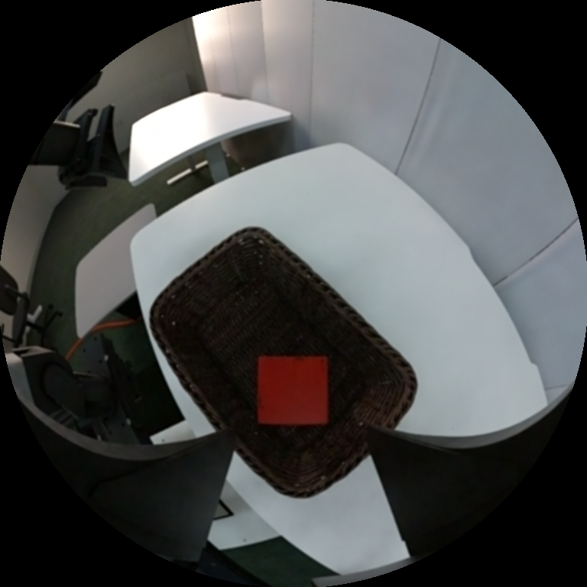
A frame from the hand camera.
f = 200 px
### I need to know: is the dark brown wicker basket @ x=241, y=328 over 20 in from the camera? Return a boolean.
False

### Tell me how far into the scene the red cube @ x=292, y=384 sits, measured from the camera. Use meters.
0.134 m

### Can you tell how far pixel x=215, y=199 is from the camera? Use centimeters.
41.2 cm

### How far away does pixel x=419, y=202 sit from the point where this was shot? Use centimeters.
41.6 cm

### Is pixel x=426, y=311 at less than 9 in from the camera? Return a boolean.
False

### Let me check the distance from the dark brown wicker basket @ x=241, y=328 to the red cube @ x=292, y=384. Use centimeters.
13.7 cm

